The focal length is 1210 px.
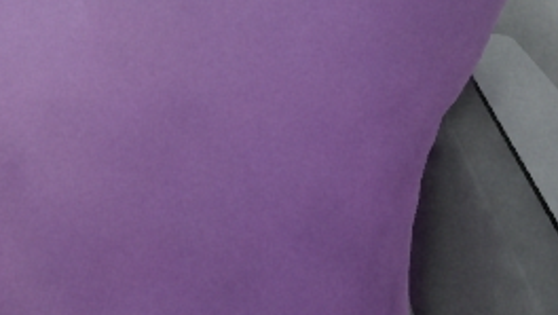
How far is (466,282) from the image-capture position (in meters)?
0.072

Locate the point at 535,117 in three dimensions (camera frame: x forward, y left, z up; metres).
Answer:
(0.077, -0.016, 0.002)

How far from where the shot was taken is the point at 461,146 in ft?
0.243

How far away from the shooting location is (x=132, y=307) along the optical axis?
67 mm

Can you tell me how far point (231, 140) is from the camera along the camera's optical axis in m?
0.066

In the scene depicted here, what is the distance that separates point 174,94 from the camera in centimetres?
6.5

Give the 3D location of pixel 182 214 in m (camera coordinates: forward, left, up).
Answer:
(0.066, 0.005, -0.003)

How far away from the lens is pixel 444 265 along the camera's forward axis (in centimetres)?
7.8

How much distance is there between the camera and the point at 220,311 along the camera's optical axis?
0.069 meters

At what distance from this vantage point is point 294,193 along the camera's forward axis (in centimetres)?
6.9

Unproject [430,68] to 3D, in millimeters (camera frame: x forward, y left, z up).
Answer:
(73, -9, 5)

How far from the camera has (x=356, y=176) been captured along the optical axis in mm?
71
